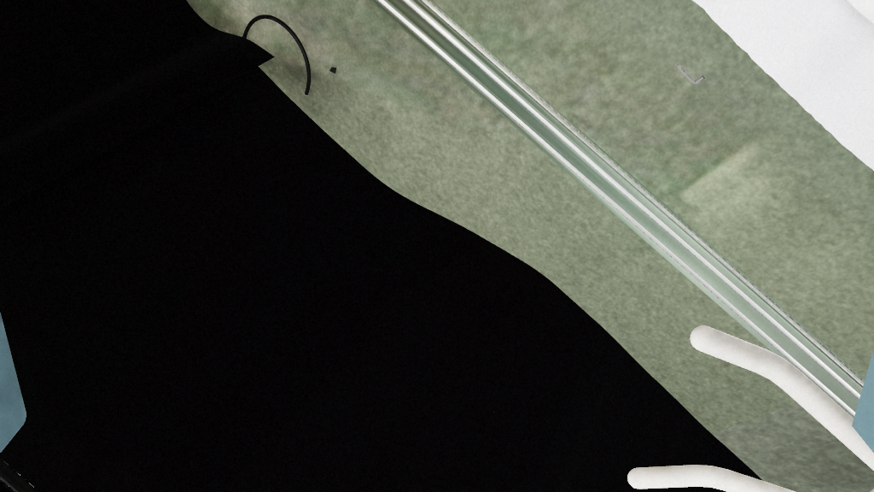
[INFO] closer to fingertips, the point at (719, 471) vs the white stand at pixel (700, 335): white stand at pixel (700, 335)
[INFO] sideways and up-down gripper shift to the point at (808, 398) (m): right: 0.06 and down: 0.04
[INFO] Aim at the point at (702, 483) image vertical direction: down
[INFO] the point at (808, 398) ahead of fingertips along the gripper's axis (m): 0.03
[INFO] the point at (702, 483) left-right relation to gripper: right
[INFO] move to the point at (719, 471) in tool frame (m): right: 0.05, down: 0.06 and forward: 0.05
